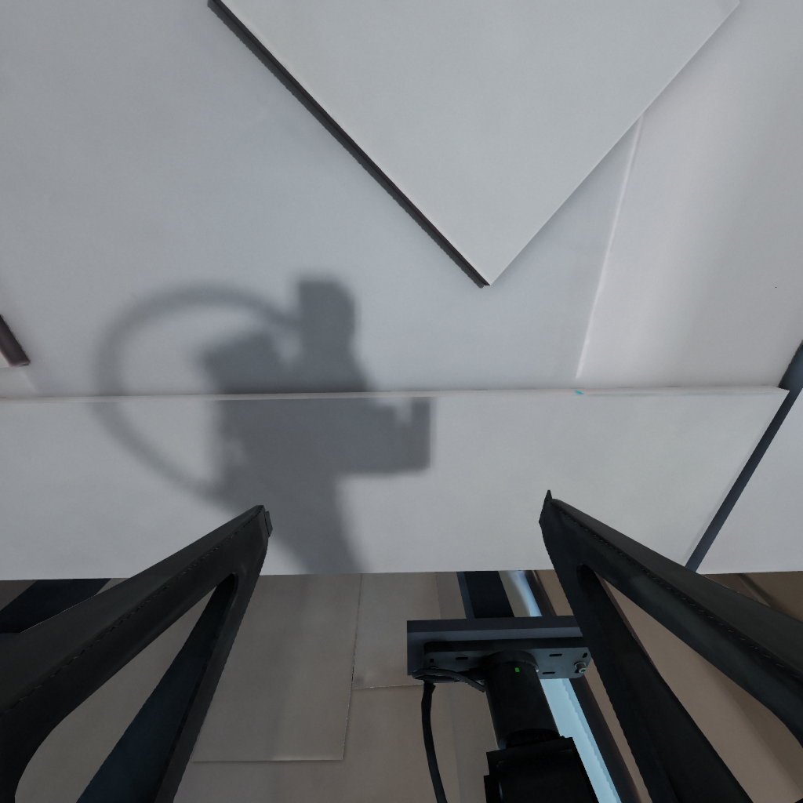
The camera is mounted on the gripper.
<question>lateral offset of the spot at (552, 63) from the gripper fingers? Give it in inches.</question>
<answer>Right 3.0 inches</answer>
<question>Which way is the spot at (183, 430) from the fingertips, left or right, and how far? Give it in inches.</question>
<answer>Left 6.9 inches</answer>
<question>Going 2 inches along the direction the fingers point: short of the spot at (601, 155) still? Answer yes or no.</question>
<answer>Yes</answer>
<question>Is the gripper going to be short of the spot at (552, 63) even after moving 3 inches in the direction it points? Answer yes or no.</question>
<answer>Yes</answer>
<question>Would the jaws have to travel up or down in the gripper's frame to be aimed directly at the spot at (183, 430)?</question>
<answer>Down</answer>
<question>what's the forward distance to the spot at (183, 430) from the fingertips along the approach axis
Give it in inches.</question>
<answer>4.6 inches</answer>
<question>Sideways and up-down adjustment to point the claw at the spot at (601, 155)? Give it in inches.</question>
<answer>Right 4.4 inches / up 5.6 inches</answer>
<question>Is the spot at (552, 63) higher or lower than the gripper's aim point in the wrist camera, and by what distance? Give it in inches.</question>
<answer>Up 7.0 inches</answer>
